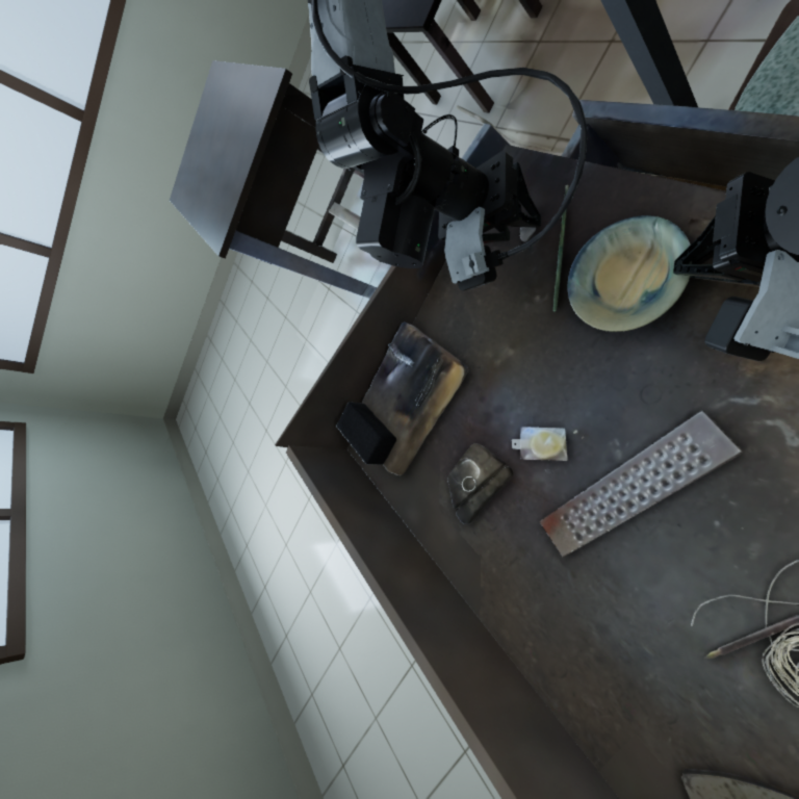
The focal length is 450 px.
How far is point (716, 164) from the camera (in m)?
0.532
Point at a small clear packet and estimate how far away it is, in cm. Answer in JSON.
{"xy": [535, 441], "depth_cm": 52.8}
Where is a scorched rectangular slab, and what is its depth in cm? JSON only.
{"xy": [419, 376], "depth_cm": 64.3}
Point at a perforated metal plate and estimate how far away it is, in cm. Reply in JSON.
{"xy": [654, 480], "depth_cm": 43.8}
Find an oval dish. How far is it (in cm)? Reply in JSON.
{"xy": [612, 265], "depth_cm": 49.6}
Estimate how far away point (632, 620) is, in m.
0.442
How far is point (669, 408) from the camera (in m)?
0.444
